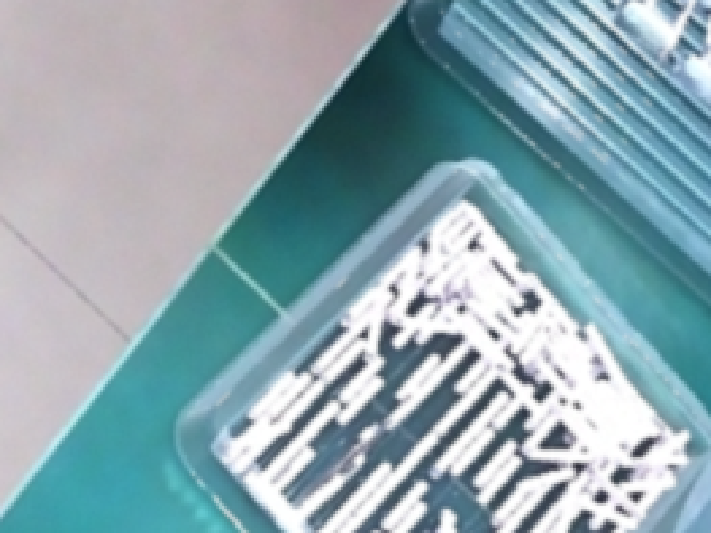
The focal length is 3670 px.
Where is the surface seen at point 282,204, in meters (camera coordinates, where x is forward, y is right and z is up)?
(1.859, -0.037, 0.031)

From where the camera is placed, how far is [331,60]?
3.064m

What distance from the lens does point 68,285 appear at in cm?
277.3

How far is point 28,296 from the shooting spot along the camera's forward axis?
9.003 ft

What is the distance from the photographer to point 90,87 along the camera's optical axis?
288.5 centimetres

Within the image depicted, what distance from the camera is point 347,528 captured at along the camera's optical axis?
5.803 ft

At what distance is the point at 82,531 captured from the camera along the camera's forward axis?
1.681 metres

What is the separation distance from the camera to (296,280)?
1.839 meters

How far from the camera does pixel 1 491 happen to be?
2641mm

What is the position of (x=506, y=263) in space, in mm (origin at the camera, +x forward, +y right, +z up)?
(1918, 79, 1)

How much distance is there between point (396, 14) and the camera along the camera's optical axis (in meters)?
1.979
